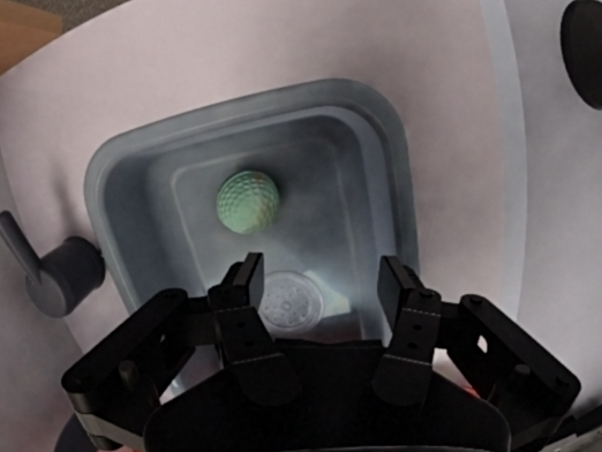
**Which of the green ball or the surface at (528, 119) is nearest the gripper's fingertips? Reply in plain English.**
Of the green ball and the surface at (528, 119), the manipulator's fingertips sit nearer to the green ball.

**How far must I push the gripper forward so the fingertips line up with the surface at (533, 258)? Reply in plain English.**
Along the gripper's pointing direction, the surface at (533, 258) lies ahead of the fingertips by 3.1cm.

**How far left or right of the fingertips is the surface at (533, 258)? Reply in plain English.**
To line the gripper up with the surface at (533, 258), it needs to move 14.6cm right.

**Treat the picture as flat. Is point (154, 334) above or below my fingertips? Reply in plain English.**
In the picture, point (154, 334) is below the fingertips.

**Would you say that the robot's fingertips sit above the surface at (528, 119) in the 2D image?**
No.

